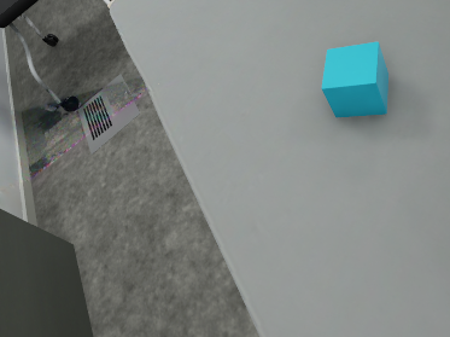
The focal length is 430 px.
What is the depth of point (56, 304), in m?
1.217
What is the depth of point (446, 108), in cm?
31.1
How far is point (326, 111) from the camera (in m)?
0.360
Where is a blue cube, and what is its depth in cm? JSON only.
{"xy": [358, 89], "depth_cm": 31.4}
